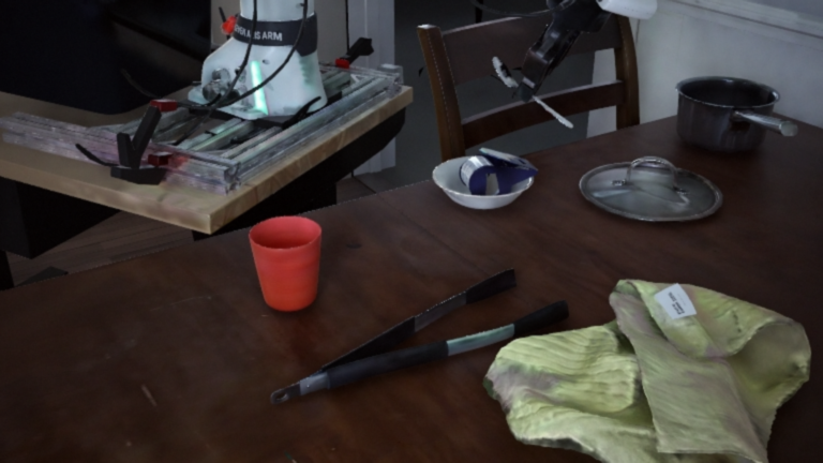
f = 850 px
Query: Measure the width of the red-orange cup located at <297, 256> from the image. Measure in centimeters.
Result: 6.7
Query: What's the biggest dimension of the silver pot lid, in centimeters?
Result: 19.1
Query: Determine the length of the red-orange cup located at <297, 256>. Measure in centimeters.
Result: 10.4
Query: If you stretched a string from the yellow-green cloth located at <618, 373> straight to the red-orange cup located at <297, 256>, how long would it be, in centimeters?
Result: 34.2
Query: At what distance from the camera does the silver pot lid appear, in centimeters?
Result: 116.0
